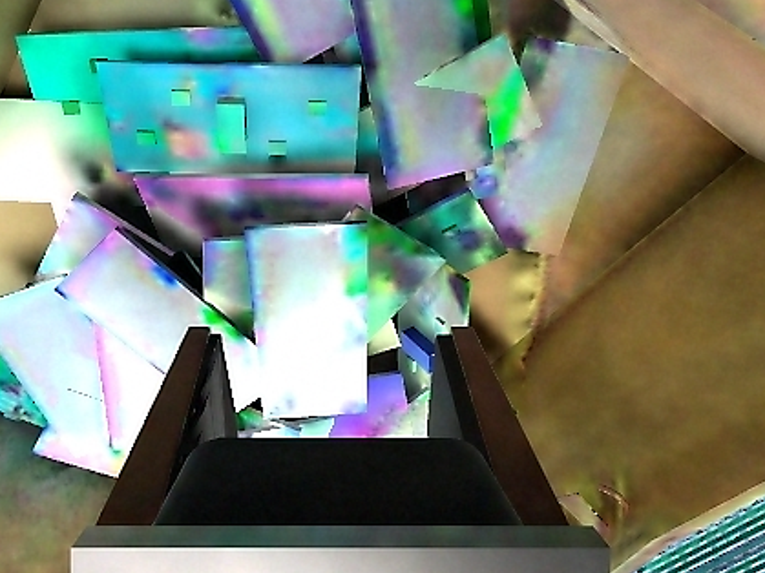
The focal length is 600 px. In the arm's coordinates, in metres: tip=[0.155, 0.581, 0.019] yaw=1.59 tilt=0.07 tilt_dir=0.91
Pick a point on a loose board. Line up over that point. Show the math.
Loose board: pixel (307, 289)
Spot straight below the gripper: (324, 309)
Error right in the image ≈ -0.004 m
Error up in the image ≈ 0.006 m
Image right, in the arm's axes = (cos(yaw), sin(yaw)) = (cos(1.59), sin(1.59)) = (-0.019, 1.000)
Image up, in the arm's axes = (-sin(yaw), cos(yaw)) = (-1.000, -0.019)
Move = error right × image right + error up × image up = -0.004 × (-0.019, 1.000) + 0.006 × (-1.000, -0.019) = (-0.006, -0.004) m
Goal = tip + move = (0.155, 0.581) + (-0.006, -0.004) = (0.149, 0.577) m
Length of the move = √((-0.006)² + (-0.004)²) = 0.007 m
Lined up before moving (within 0.02 m)? 0.007 < 0.02, so yes
